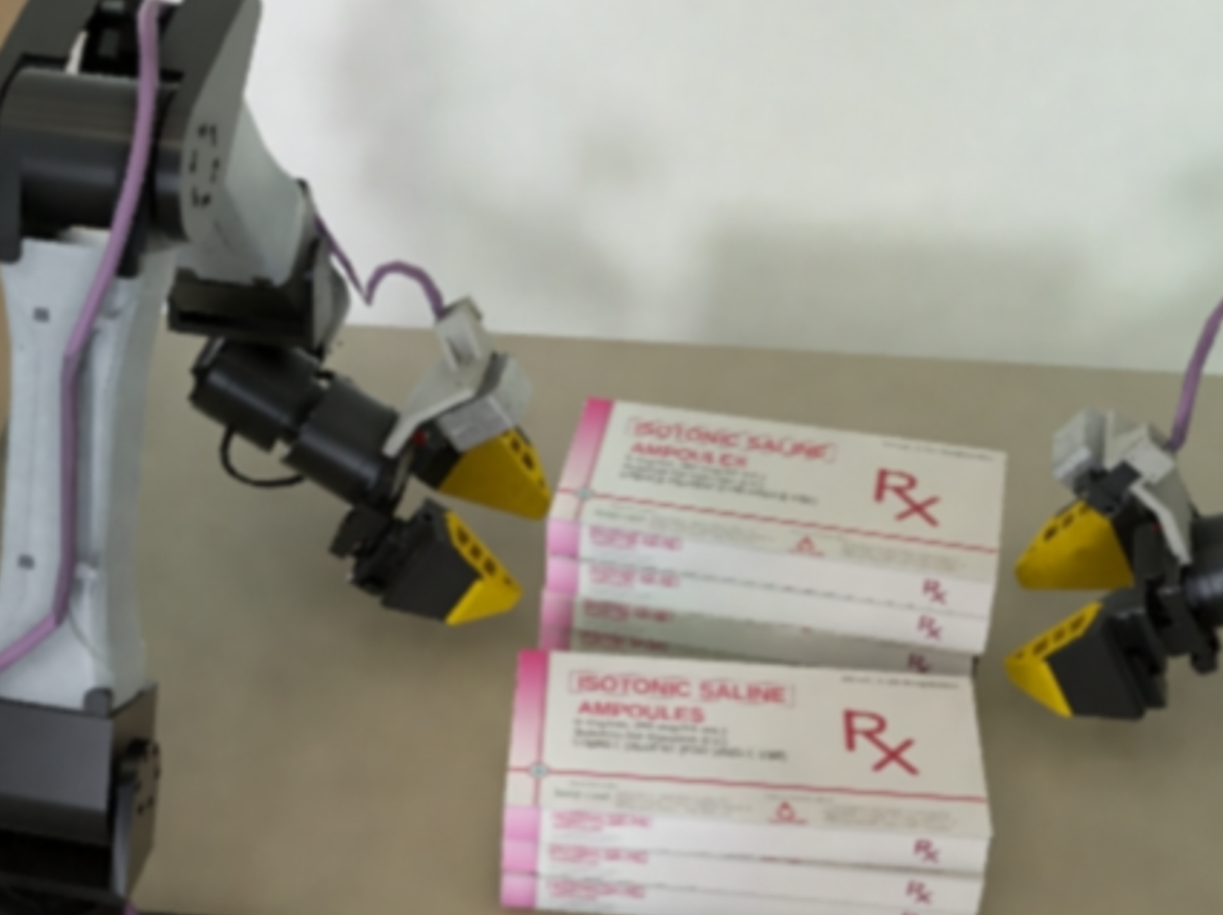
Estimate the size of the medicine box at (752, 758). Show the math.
Real size ≈ 22.2 cm
Edge pixels: (512, 742), (983, 775)
Apparent size = sqrt((983 - 512)^2 + (775 - 742)^2) = 472 px
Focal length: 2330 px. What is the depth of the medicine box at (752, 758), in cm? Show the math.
Distance from the camera = focal length * real size / apparent size = 2330 * 22.2 / 472 = 109.6 cm
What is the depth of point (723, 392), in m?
1.475
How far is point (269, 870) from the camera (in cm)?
114.8
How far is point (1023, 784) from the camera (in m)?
1.195
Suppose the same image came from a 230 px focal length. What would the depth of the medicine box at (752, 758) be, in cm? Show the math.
Distance from the camera = focal length * real size / apparent size = 230 * 22.2 / 472 = 10.8 cm
